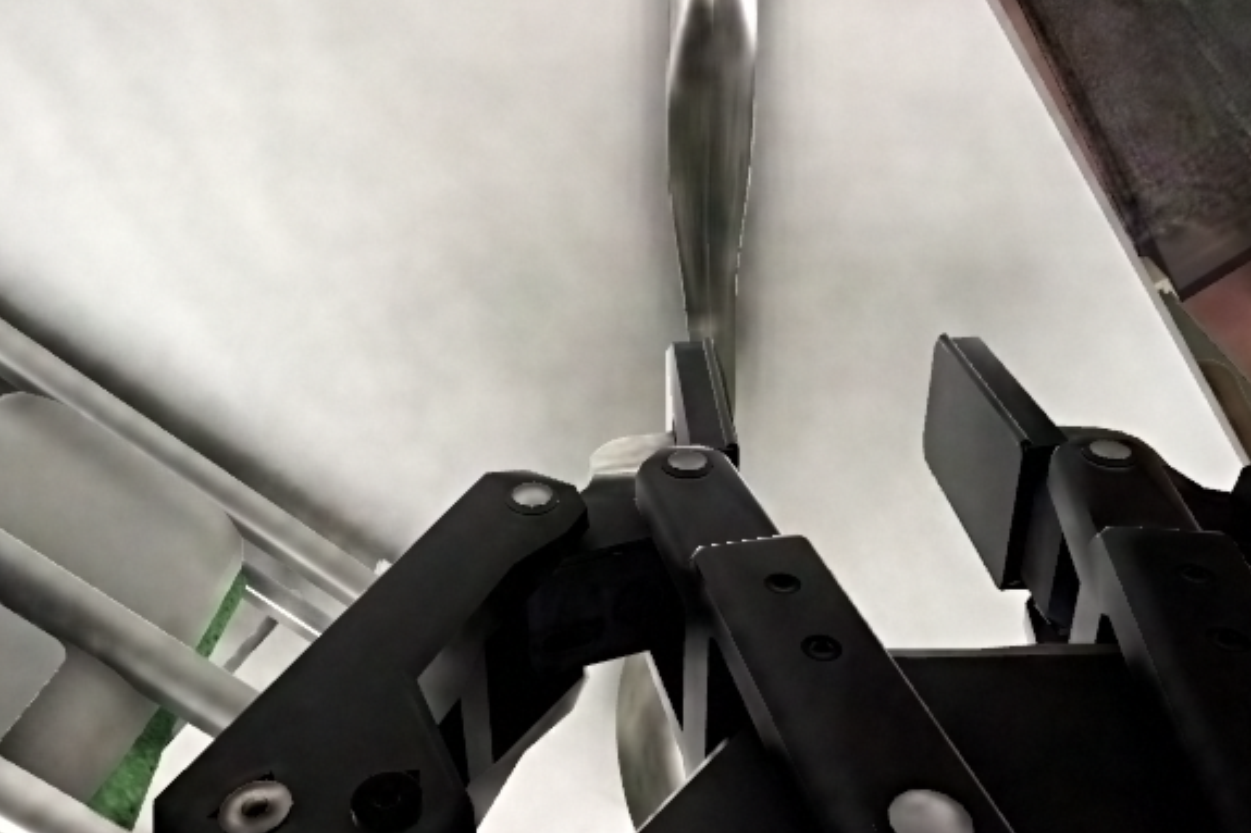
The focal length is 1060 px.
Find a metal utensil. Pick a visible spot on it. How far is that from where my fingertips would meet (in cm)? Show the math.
Where the fingertips would meet: at (813, 393), depth ≈ 16.9 cm
Metal utensil: at (716, 103), depth ≈ 19.1 cm
Forward = object depth - fingertip depth = 19.1 - 16.9 = 2.2 cm
Right of the fingertips ≈ -1.3 cm
Down from the fingertips ≈ -5.2 cm
Distance = sqrt(forward^2 + right^2 + down^2) = sqrt(2.2^2 + (-1.3)^2 + (-5.2)^2) = 5.8 cm
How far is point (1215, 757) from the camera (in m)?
0.075
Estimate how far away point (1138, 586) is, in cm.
9.3
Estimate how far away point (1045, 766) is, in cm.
8.3
